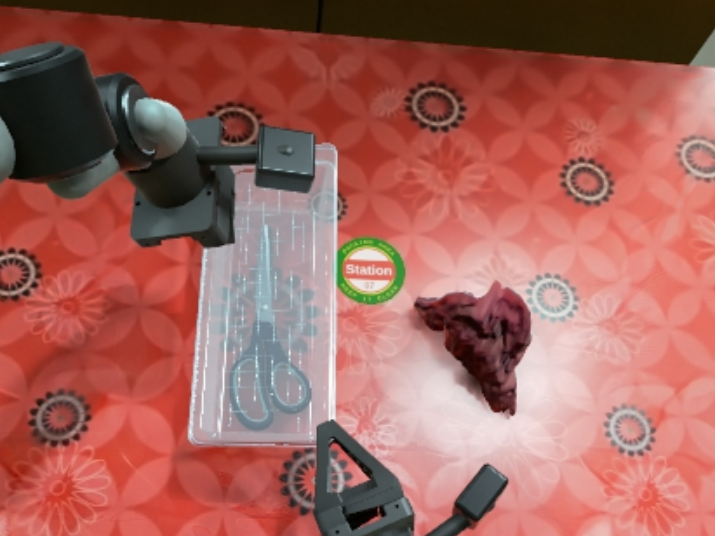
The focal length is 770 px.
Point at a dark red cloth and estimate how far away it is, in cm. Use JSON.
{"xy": [487, 321], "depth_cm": 71.9}
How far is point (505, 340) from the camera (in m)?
0.727
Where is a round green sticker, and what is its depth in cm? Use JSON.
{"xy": [364, 261], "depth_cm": 77.5}
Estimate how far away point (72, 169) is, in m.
0.412
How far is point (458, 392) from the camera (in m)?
0.735
